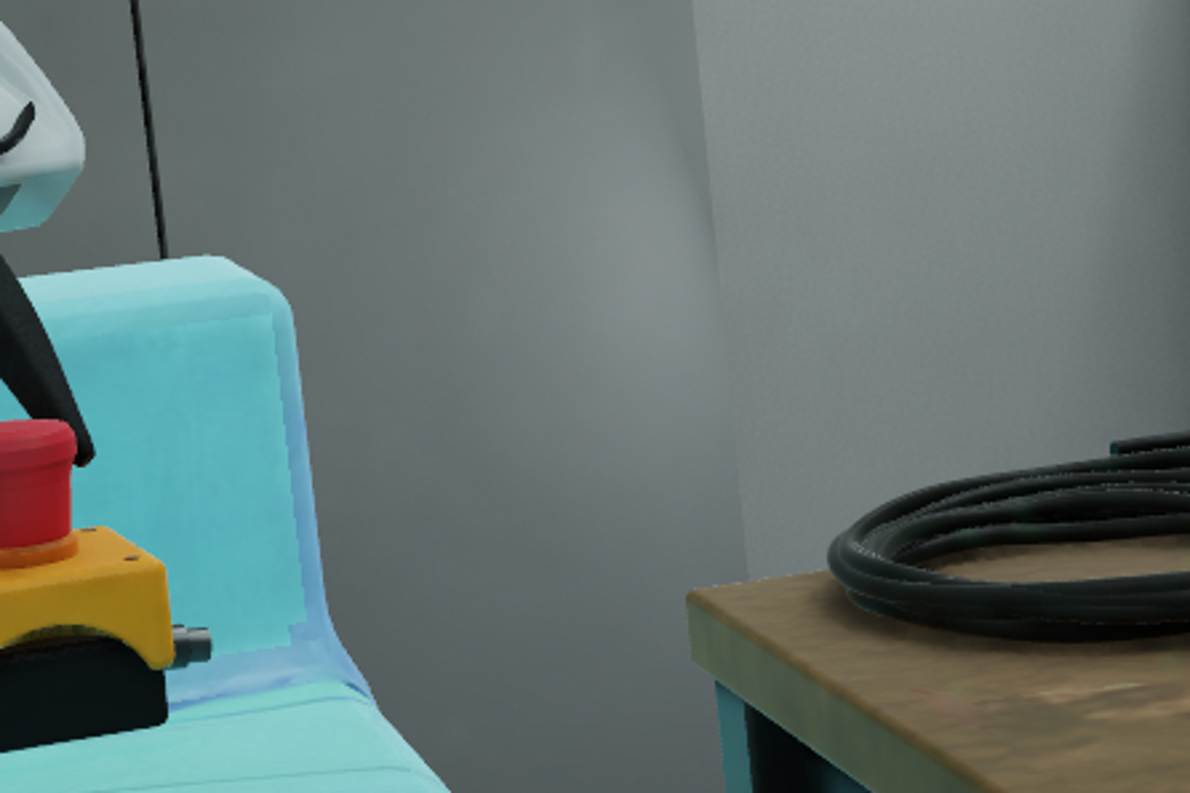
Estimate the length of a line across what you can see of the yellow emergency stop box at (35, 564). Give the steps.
Physical size ~ 10.0 cm
Endpoints: (11, 419), (66, 741)
Apparent size = sqrt((66 - 11)**2 + (741 - 419)**2) = 327 px
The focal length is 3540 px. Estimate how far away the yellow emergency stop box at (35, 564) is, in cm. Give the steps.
Depth = focal length * physical size / apparent size = 3540 * 10.0 / 327 = 108.3 cm
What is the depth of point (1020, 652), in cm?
102.7
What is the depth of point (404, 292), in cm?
282.0
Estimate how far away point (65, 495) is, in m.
1.09
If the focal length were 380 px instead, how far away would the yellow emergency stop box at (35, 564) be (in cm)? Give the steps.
Depth = focal length * physical size / apparent size = 380 * 10.0 / 327 = 11.6 cm
